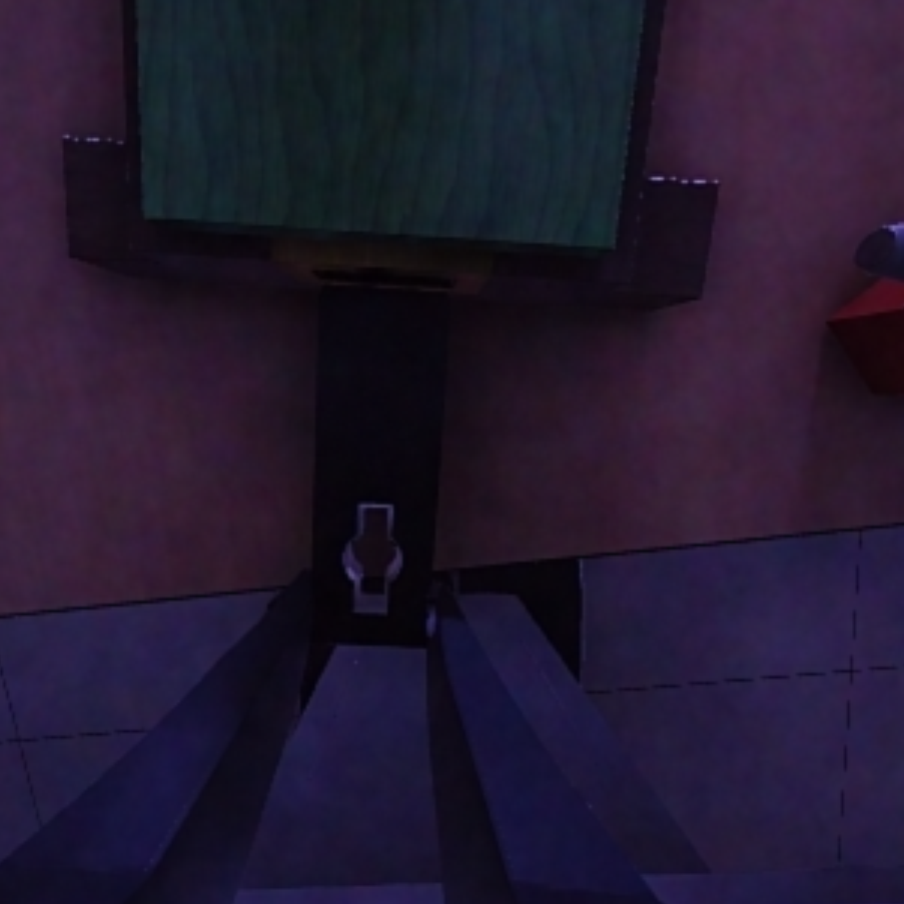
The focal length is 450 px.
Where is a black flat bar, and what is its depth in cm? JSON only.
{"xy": [358, 412], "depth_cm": 9.2}
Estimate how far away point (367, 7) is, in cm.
6.9
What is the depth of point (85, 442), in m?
0.13
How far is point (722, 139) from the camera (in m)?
0.12
